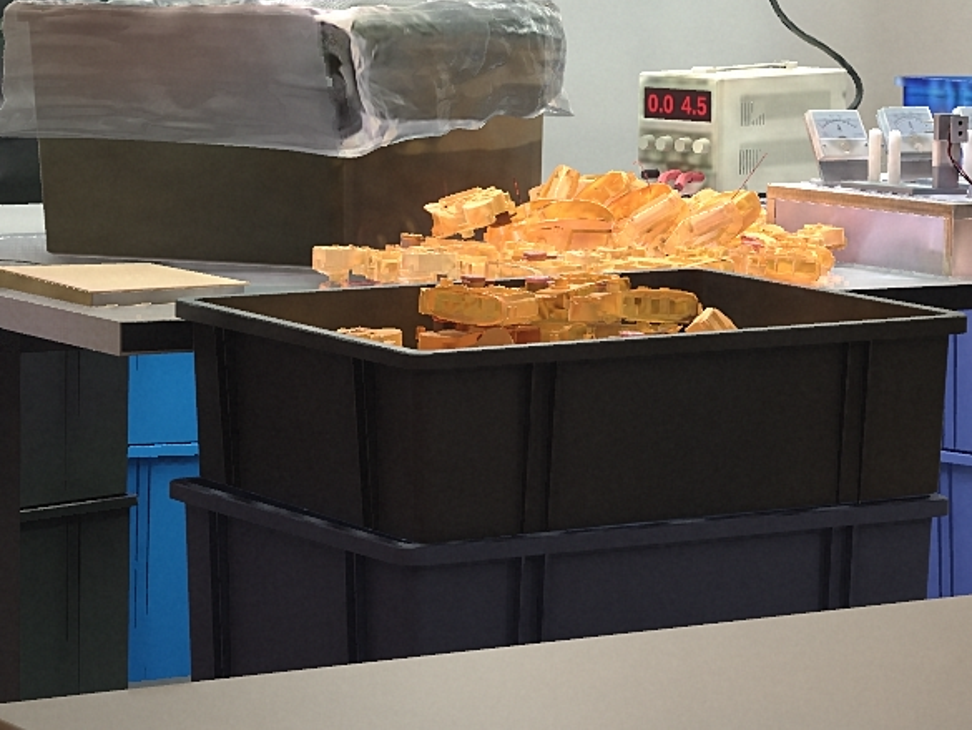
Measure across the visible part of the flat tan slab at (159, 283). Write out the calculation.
Physical span ≈ 22.0 cm
Endpoints: (6, 288), (245, 281)
Span in pixels = √((245 − 6)² + (288 − 281)²) = 239 px
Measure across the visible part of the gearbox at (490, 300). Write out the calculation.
Physical span ≈ 10.1 cm
Endpoints: (420, 293), (538, 306)
Span in pixels = √((538 − 420)² + (306 − 293)²) = 119 px
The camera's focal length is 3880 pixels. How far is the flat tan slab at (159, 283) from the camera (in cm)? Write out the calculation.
Distance = focal length × physical span ÷ span in pixels = 3880 × 22.0 ÷ 239 = 357.2 cm
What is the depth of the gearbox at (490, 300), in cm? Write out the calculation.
Distance = focal length × physical span ÷ span in pixels = 3880 × 10.1 ÷ 119 = 329.3 cm
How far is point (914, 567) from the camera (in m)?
3.196
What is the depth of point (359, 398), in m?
2.980
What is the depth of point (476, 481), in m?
2.950
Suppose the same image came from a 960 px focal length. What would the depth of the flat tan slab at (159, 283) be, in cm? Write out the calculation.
Distance = focal length × physical span ÷ span in pixels = 960 × 22.0 ÷ 239 = 88.4 cm
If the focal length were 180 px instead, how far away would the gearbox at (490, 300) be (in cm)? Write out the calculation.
Distance = focal length × physical span ÷ span in pixels = 180 × 10.1 ÷ 119 = 15.3 cm
